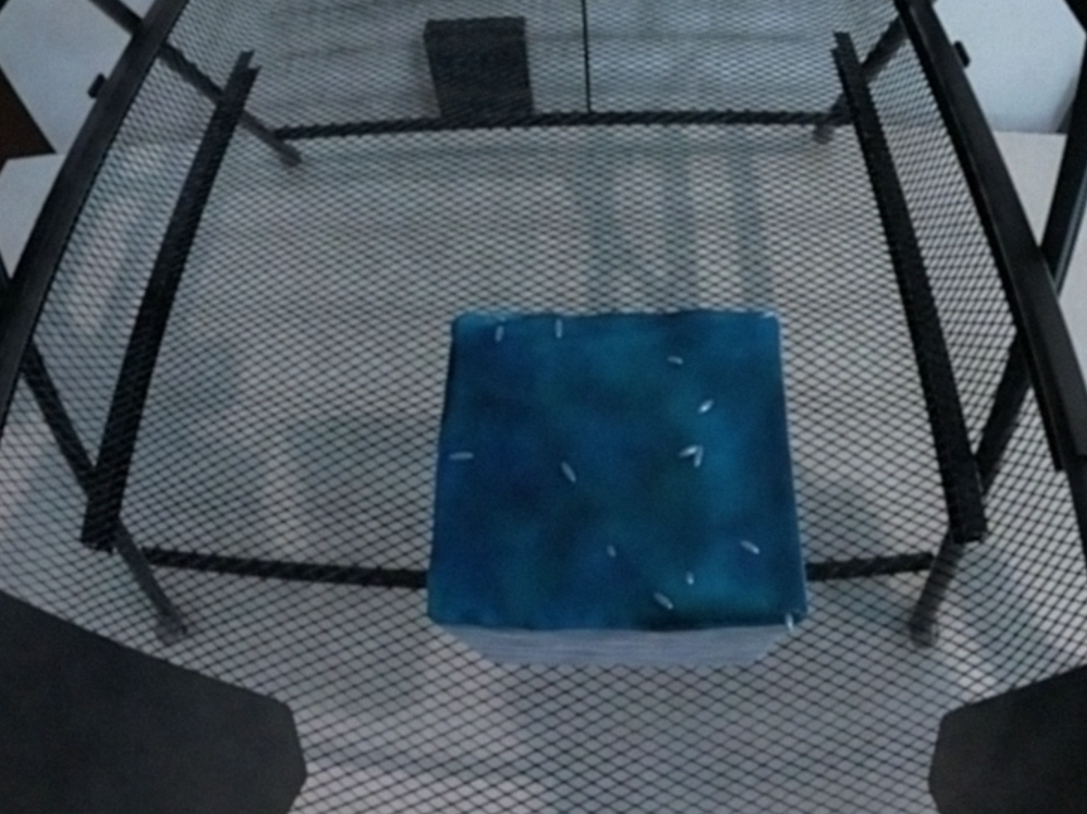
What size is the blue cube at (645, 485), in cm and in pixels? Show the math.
Actual size: about 5.7 cm
Edge pixels: (434, 490), (794, 482)
Size in the image = sqrt((794 - 434)^2 + (490 - 482)^2) = 360 px
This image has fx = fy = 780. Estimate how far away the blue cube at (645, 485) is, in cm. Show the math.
Distance from the camera = focal length * actual size / size in the image = 780 * 5.7 / 360 = 12.3 cm
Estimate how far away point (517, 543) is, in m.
0.11
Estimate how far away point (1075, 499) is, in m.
0.15
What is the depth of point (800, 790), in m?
0.23
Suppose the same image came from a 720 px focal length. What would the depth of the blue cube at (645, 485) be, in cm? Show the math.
Distance from the camera = focal length * actual size / size in the image = 720 * 5.7 / 360 = 11.4 cm
